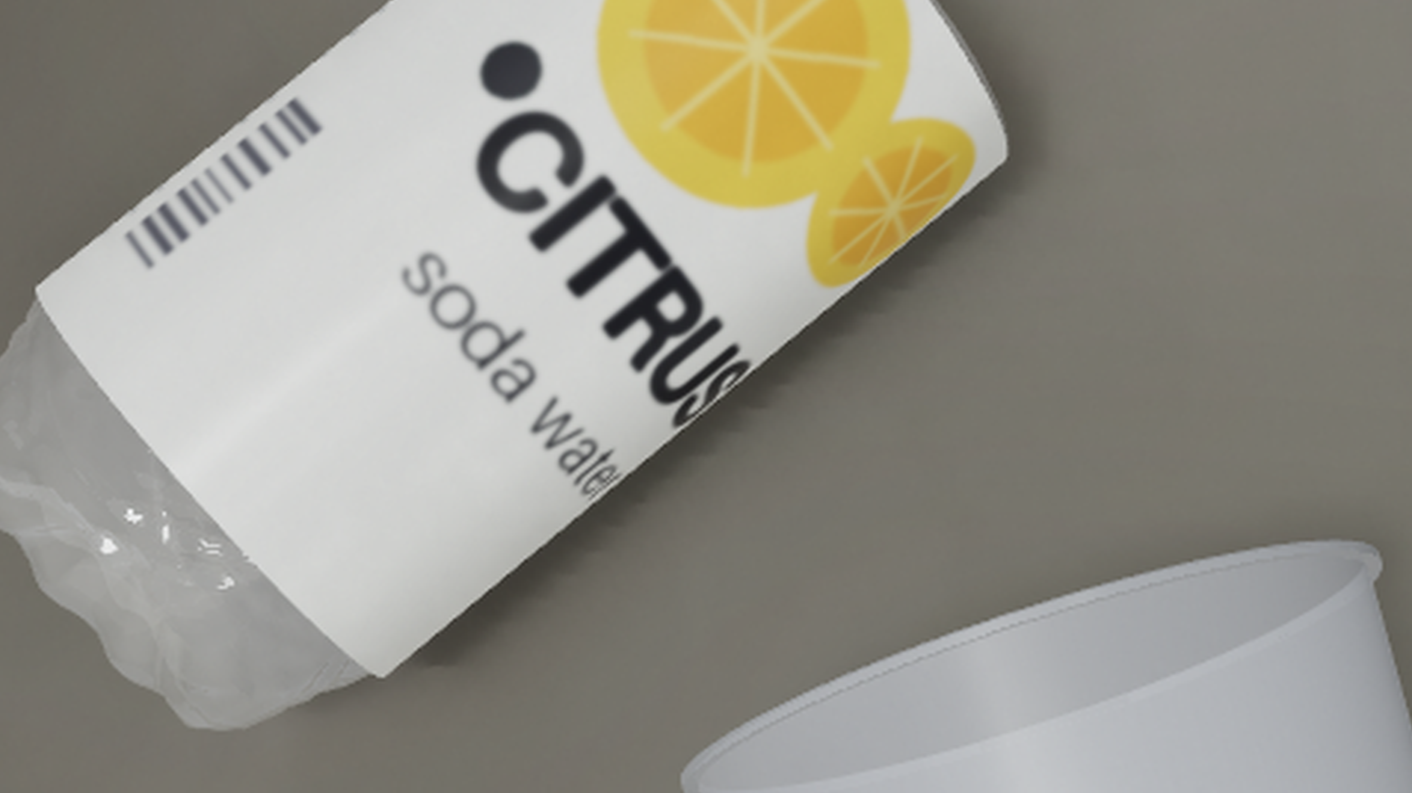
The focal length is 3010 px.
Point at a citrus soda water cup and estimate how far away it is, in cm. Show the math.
Position in the image: (220, 510)
Endpoints: (308, 68), (633, 470)
Apparent span = √((633 − 308)² + (470 − 68)²) = 517 px
Physical span ≈ 5.8 cm
Depth = focal length × physical span / apparent span = 3010 × 5.8 / 517 = 33.8 cm
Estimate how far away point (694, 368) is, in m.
0.35
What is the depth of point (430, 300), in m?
0.33
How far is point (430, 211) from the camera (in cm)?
33.1
